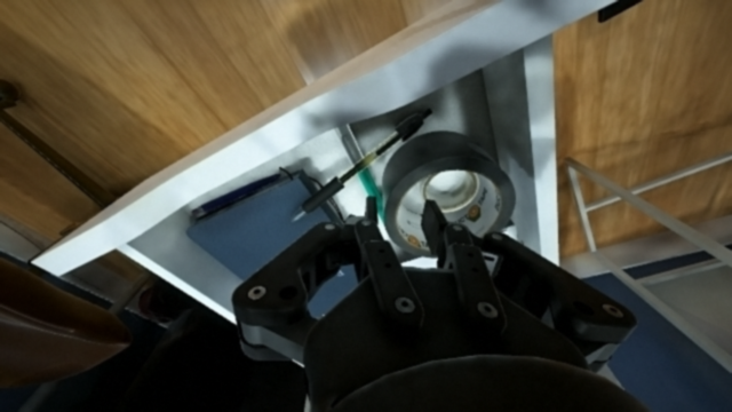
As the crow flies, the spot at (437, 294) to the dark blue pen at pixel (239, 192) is 20.2 cm.
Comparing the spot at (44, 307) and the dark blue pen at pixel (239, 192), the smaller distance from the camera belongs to the dark blue pen at pixel (239, 192).
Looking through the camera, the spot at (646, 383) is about 69.4 cm away.
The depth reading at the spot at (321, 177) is 22.3 cm.
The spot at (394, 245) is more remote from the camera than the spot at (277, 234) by 4.9 cm.
